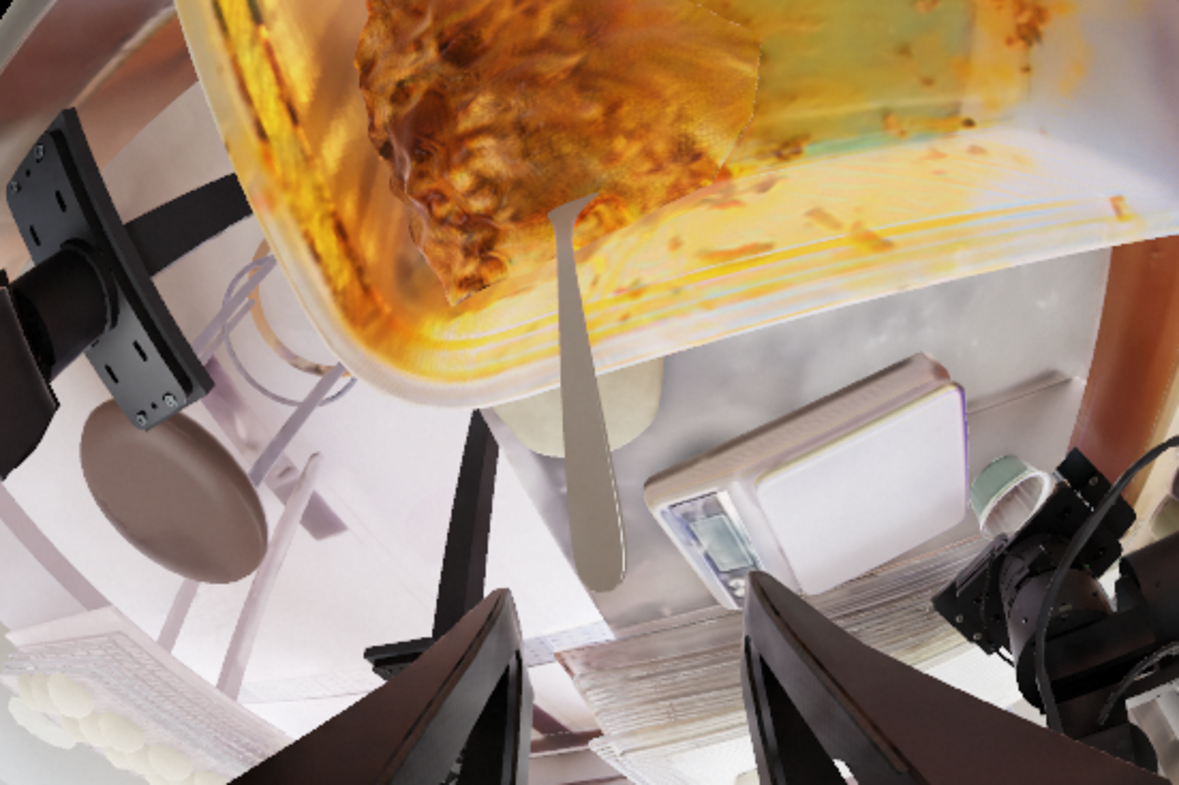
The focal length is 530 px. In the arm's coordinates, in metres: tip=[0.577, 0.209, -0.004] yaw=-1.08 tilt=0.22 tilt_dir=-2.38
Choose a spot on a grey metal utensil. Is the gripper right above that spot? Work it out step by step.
Grey metal utensil: pixel (591, 542)
Where the gripper would land: (606, 455)
Gap right in the picture ≈ -0.006 m
Gap up in the picture ≈ -0.015 m
Picture right, in the arm's axes = (cos(yaw), sin(yaw)) = (cos(-1.08), sin(-1.08)) = (0.471, -0.882)
Picture up, in the arm's axes = (-sin(yaw), cos(yaw)) = (0.882, 0.471)
Move = gap right × picture right + gap up × picture up = -0.006 × (0.471, -0.882) + (-0.015) × (0.882, 0.471) = (-0.016, -0.002) m
New position = tip + move = (0.577, 0.209) + (-0.016, -0.002) = (0.561, 0.207) m
Distance to move = √((-0.016)² + (-0.002)²) = 0.016 m
Lined up (within 0.02 m)? 0.016 < 0.02, so yes
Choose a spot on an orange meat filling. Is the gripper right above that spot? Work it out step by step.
Orange meat filling: pixel (456, 105)
Where the gripper would land: (606, 455)
Gap right in the picture ≈ -0.035 m
Gap up in the picture ≈ 0.085 m
Picture right, in the arm's axes = (cos(yaw), sin(yaw)) = (cos(-1.08), sin(-1.08)) = (0.471, -0.882)
Picture up, in the arm's axes = (-sin(yaw), cos(yaw)) = (0.882, 0.471)
Move = gap right × picture right + gap up × picture up = -0.035 × (0.471, -0.882) + 0.085 × (0.882, 0.471) = (0.058, 0.071) m
New position = tip + move = (0.577, 0.209) + (0.058, 0.071) = (0.635, 0.280) m
Distance to move = √(0.058² + 0.071²) = 0.092 m
Lined up (within 0.02 m)? 0.092 ≥ 0.02, so no
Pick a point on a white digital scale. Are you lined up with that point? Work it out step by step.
White digital scale: pixel (867, 458)
Where the gripper would land: (606, 455)
Gap right in the picture ≈ 0.164 m
Gap up in the picture ≈ -0.120 m
Picture right, in the arm's axes = (cos(yaw), sin(yaw)) = (cos(-1.08), sin(-1.08)) = (0.471, -0.882)
Picture up, in the arm's axes = (-sin(yaw), cos(yaw)) = (0.882, 0.471)
Move = gap right × picture right + gap up × picture up = 0.164 × (0.471, -0.882) + (-0.120) × (0.882, 0.471) = (-0.029, -0.201) m
New position = tip + move = (0.577, 0.209) + (-0.029, -0.201) = (0.548, 0.008) m
Distance to move = √((-0.029)² + (-0.201)²) = 0.203 m
Lined up (within 0.02 m)? 0.203 ≥ 0.02, so no
